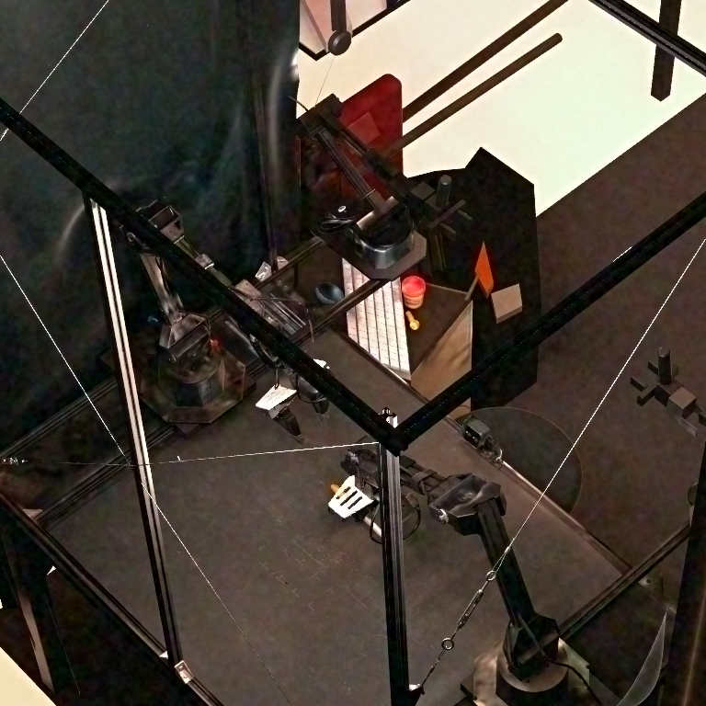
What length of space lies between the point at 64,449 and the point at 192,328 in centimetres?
35.6

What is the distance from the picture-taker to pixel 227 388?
13.529 feet

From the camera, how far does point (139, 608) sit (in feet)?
12.65

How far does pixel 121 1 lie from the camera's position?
11.743 feet

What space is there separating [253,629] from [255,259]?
878mm

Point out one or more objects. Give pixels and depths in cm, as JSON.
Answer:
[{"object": "dough tub", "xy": [411, 288], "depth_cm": 446.0}]

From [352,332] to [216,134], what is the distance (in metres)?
0.65

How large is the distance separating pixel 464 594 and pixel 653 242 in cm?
134.1

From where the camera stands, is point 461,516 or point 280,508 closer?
point 461,516

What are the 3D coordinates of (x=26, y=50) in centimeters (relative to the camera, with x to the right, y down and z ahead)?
(-54.6, -50.6, 348.5)

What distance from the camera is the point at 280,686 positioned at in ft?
12.28

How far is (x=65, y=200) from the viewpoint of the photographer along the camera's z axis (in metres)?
3.77

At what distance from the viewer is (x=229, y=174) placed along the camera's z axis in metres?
4.06

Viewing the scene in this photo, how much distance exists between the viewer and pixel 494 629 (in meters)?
3.80

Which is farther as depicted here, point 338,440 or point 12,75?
point 338,440

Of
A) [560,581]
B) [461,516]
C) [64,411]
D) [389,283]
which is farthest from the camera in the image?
[389,283]

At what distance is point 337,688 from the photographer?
3734mm

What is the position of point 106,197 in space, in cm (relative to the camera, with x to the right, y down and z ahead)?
(-32.4, -20.5, 273.9)
